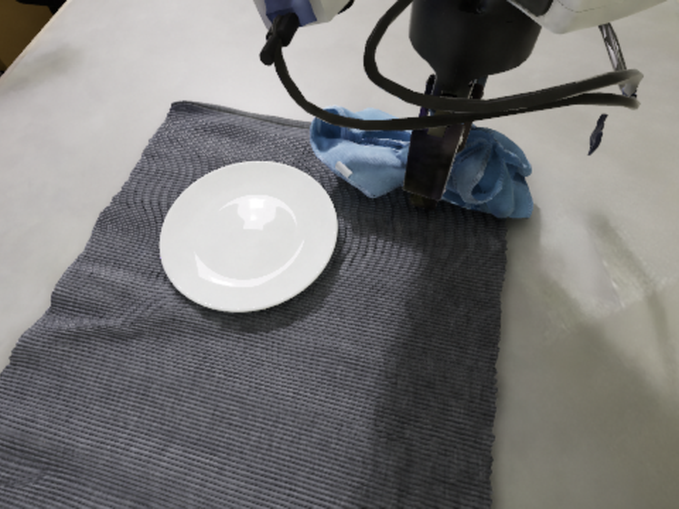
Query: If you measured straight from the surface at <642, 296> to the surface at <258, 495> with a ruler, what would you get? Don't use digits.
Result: Twelve inches.
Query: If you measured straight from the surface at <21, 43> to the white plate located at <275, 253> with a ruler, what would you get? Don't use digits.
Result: Seventy-five inches.
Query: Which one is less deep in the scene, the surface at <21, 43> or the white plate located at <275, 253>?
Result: The white plate located at <275, 253>.
